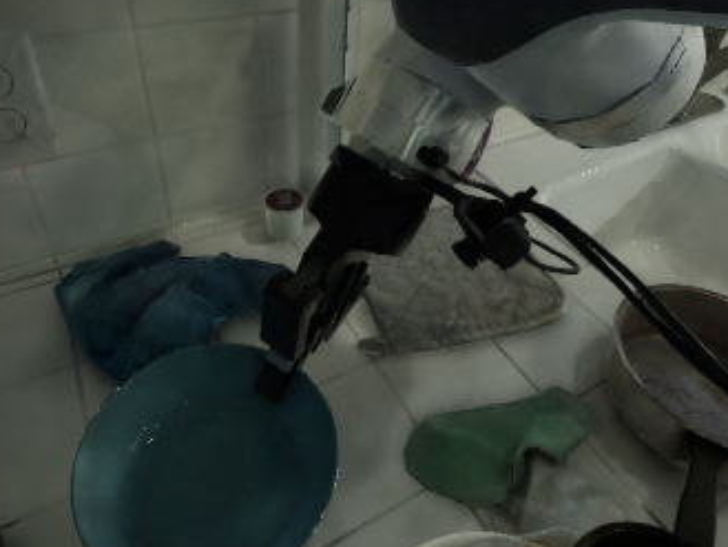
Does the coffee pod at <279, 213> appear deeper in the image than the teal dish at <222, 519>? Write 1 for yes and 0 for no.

1

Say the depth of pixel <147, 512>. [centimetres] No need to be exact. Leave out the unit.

34

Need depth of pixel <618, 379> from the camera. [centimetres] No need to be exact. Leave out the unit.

46

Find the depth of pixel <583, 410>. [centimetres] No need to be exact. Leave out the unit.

45

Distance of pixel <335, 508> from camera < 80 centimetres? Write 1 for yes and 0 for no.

1

